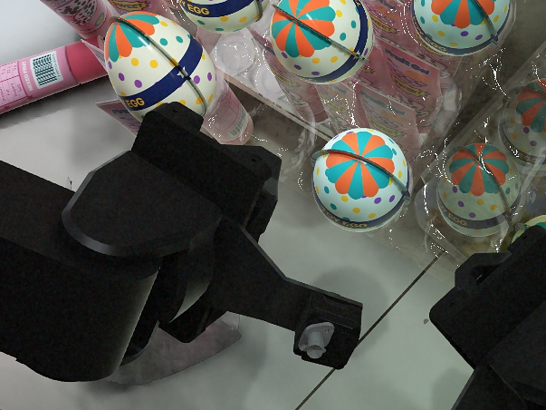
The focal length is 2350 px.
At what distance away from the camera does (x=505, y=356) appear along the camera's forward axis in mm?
1036

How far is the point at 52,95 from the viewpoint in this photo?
144.1 cm

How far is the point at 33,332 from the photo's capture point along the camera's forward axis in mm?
1025

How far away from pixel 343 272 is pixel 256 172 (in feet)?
1.06

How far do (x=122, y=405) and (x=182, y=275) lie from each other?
0.36 meters

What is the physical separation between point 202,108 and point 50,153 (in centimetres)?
27.8

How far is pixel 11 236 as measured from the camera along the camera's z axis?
3.307ft

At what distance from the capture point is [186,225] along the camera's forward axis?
3.435 ft

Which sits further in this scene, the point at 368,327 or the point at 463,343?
the point at 368,327

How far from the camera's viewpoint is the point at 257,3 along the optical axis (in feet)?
3.84

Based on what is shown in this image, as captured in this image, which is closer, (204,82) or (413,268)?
(204,82)

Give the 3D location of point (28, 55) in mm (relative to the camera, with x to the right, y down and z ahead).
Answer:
(-151, -92, 1448)

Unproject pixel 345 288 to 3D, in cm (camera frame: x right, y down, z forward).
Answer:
(4.3, 5.0, 139.3)

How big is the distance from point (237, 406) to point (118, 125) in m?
0.19

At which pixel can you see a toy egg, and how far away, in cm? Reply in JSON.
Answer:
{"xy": [174, 67], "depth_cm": 116.0}

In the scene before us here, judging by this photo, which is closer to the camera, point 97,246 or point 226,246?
point 97,246

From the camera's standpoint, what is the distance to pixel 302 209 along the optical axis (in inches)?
55.31

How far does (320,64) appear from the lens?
1.14 m
